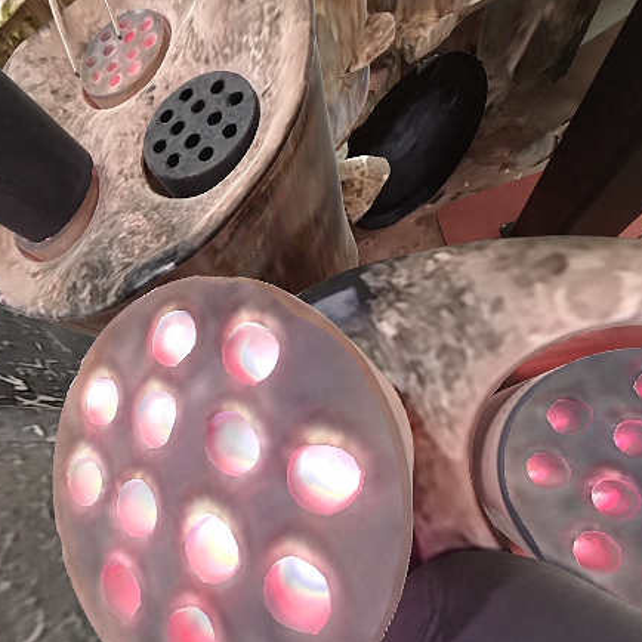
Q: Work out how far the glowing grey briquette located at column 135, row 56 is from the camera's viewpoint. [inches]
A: 12.6
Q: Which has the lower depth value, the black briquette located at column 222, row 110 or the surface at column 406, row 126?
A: black briquette located at column 222, row 110
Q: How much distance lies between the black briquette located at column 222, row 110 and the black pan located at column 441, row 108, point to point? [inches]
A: 33.5
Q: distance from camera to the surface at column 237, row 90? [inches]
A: 10.5
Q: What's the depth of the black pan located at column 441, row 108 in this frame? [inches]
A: 37.5
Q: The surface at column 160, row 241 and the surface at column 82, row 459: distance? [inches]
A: 7.1
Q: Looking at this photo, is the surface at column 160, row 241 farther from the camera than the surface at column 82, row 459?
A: yep
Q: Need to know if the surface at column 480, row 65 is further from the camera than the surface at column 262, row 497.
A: yep
